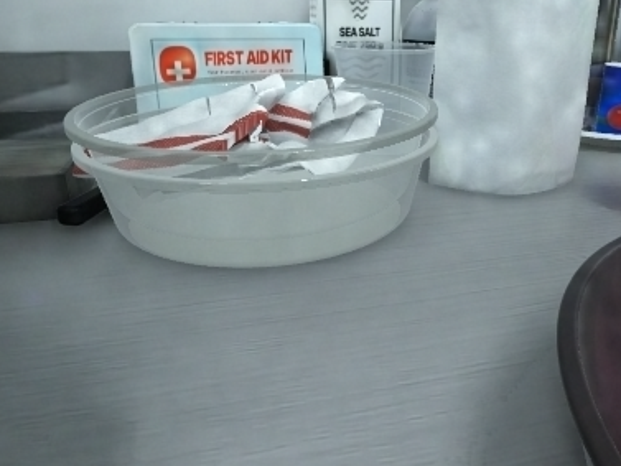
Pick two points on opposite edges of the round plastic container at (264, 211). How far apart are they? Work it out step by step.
True size: about 19.6 cm
Edges: (107, 207), (413, 194)
Size in pixels = sqrt((413 - 107)^2 + (207 - 194)^2) = 306 px
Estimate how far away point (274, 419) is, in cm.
21.4
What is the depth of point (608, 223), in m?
0.41
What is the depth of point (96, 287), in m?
0.31
